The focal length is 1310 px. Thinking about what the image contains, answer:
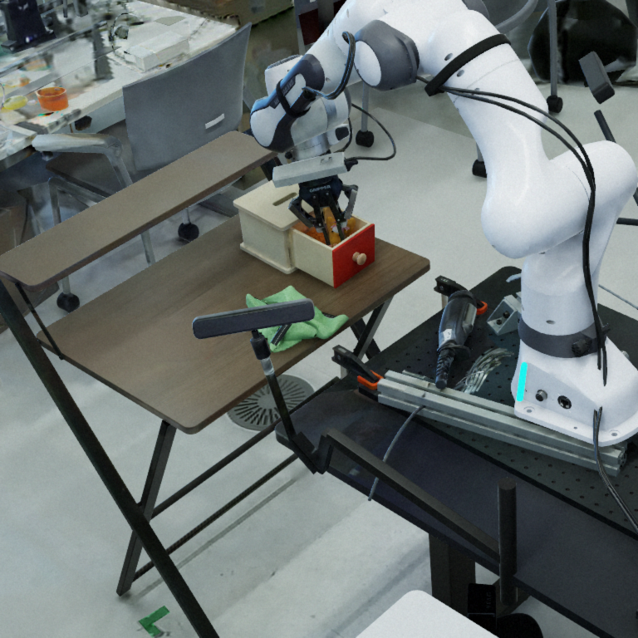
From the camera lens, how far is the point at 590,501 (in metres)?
1.88

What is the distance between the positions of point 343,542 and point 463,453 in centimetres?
96.0

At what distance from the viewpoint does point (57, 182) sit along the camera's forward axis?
3.48m

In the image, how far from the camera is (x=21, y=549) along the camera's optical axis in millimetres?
2984

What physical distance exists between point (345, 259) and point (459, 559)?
1.966ft

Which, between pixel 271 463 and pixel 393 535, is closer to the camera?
pixel 393 535

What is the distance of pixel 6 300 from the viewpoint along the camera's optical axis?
2412 millimetres

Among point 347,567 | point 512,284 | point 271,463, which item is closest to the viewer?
point 512,284

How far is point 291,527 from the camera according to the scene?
9.708 ft

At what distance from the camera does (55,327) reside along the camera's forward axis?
8.070 feet

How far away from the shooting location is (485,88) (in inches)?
70.57

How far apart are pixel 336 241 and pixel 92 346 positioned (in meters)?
0.49

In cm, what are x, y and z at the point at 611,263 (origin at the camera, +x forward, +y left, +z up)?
(371.7, -83.2, 15.7)

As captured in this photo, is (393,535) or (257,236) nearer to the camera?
(257,236)

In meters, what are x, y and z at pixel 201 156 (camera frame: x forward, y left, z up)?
(2.690, 0.242, 0.334)

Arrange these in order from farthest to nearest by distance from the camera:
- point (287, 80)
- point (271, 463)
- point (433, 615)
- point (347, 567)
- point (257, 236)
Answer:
point (271, 463), point (347, 567), point (257, 236), point (287, 80), point (433, 615)

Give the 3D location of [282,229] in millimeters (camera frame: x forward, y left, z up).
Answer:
(2468, 70, 169)

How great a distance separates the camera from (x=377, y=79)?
6.190 ft

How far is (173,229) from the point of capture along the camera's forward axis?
410.7 centimetres

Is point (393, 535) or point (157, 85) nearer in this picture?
point (393, 535)

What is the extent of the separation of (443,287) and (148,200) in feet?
2.07

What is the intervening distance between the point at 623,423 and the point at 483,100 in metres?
0.52

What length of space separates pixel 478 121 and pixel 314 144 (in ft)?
1.96
